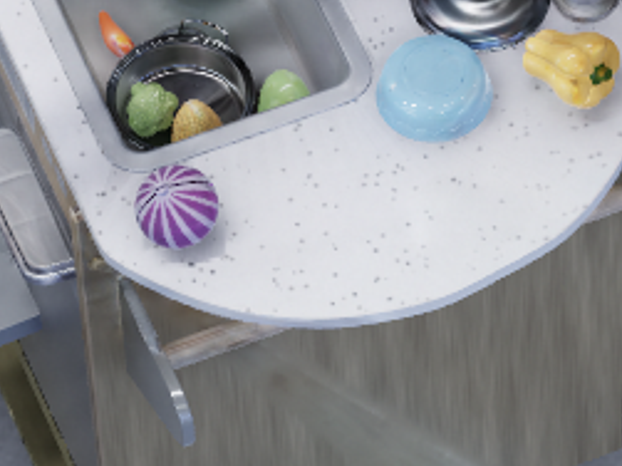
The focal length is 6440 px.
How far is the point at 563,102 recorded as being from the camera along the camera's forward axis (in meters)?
4.261

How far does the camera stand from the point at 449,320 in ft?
14.829

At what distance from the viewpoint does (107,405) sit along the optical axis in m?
4.432

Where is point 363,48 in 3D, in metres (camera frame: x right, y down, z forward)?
(0.035, -0.123, 4.287)

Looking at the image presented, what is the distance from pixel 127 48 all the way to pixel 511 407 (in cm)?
46.9

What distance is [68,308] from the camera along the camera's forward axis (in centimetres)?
447.8

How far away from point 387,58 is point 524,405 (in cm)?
45.2

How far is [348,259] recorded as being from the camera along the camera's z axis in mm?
4198

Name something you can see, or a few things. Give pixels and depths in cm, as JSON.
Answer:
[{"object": "yellow bell pepper", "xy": [583, 85], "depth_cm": 422.7}, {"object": "purple striped vegetable", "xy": [169, 209], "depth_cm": 417.1}, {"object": "black pan lid", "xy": [489, 16], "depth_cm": 428.7}]

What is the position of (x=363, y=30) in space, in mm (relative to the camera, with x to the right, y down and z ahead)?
(35, -135, 4298)

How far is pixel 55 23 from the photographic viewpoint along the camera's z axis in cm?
430.5

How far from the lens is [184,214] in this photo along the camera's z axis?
417.2cm

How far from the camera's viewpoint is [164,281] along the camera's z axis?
419.3 cm
